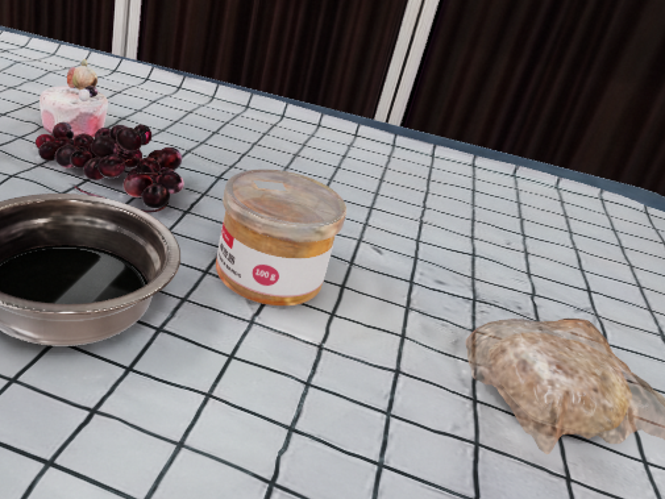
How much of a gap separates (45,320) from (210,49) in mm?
875

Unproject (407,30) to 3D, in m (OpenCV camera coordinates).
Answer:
(0.121, -0.365, 1.032)

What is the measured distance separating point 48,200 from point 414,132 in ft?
1.833

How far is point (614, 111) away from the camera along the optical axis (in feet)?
3.343

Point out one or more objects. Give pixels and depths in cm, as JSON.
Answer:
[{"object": "plastic wrapped bread bun", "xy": [544, 356], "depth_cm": 39.4}, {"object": "steel bowl", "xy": [70, 267], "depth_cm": 39.1}, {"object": "plastic jar", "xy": [282, 265], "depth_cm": 40.9}]

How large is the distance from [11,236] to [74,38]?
903mm

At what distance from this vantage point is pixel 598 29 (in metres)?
0.974

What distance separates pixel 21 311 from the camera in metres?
0.310

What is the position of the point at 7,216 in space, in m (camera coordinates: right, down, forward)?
(-0.209, -0.021, 0.374)

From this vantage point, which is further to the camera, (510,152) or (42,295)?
(510,152)

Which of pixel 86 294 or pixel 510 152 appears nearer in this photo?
pixel 86 294

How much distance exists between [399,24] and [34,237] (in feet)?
2.630

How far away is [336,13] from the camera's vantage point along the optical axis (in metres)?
1.033

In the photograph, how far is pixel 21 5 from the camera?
1.159 m

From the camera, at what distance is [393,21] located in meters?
1.034

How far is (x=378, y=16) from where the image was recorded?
40.52 inches

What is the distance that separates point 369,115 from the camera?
3.652ft
